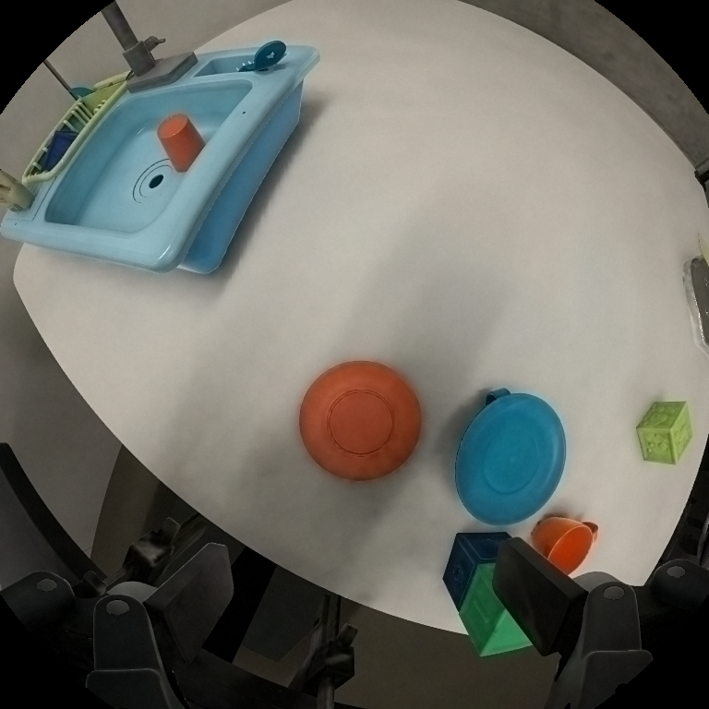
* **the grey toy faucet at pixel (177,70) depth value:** 158mm
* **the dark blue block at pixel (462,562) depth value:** 191mm
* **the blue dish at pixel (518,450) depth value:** 184mm
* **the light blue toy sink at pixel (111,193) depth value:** 212mm
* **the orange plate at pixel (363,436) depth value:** 220mm
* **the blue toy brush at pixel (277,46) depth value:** 137mm
